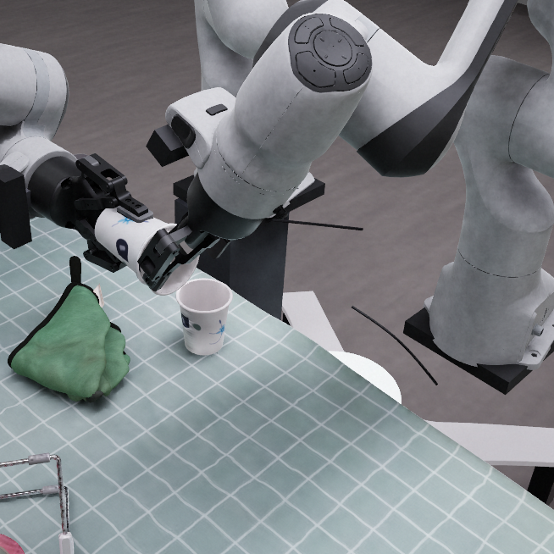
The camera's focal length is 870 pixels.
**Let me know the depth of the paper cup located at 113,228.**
0.945 m

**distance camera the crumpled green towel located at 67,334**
1.110 m

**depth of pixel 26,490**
0.971 m

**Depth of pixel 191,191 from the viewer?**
0.793 m

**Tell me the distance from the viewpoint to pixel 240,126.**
0.693 m

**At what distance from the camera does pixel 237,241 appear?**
1.432 m

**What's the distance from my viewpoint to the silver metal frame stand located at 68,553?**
0.848 m

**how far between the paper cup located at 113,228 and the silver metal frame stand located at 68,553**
0.336 m

